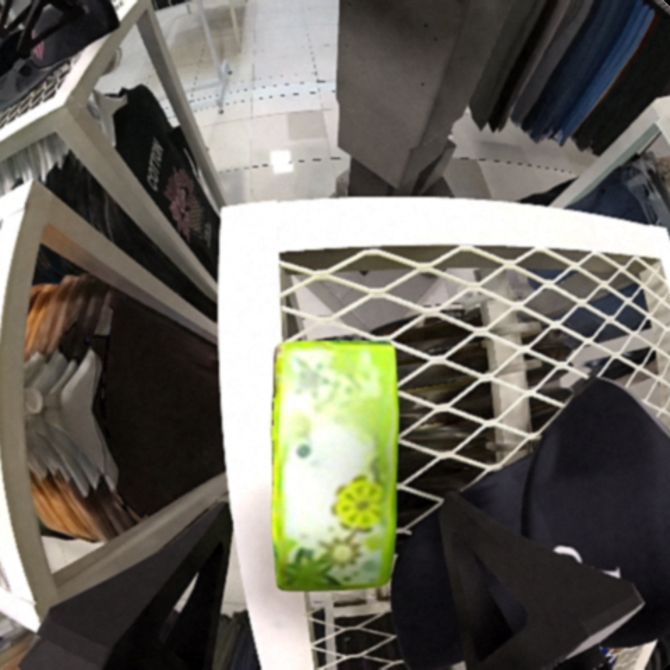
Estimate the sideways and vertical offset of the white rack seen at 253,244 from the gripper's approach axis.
left by 0.043 meters / up by 0.086 meters
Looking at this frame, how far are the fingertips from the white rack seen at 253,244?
0.139 meters
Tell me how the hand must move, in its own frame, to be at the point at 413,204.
right by 0.048 meters / up by 0.111 meters / forward by 0.113 meters
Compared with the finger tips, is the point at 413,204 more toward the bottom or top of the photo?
top
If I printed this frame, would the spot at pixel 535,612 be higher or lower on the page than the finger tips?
lower
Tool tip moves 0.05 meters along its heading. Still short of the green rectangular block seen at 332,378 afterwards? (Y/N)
N
